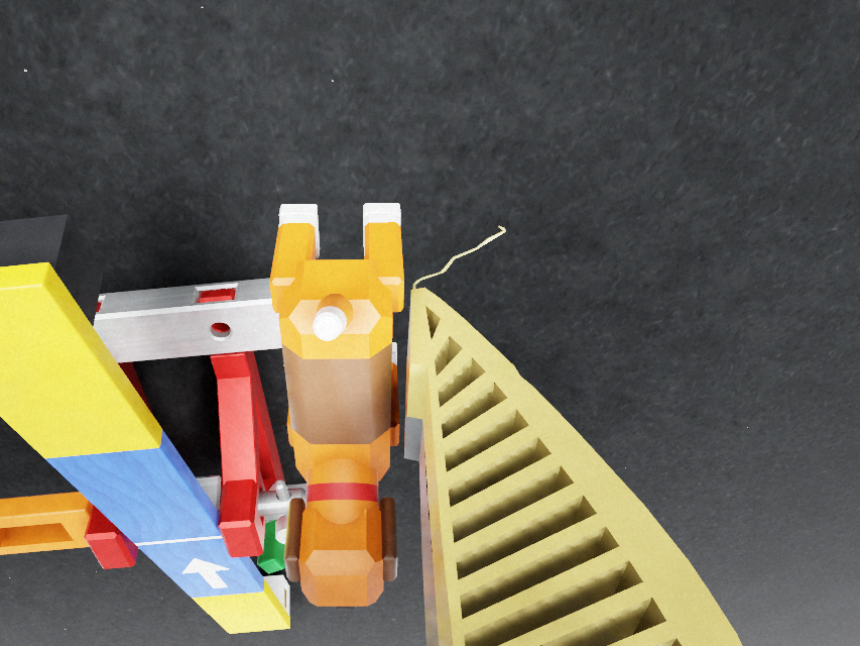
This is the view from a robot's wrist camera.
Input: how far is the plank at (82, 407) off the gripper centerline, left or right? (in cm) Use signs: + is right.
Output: -6.1
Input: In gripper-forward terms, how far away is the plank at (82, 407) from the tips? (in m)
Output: 0.030
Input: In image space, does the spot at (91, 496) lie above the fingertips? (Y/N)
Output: N
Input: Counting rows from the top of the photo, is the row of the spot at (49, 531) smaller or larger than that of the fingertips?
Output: larger
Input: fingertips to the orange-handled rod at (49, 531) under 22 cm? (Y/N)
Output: Y
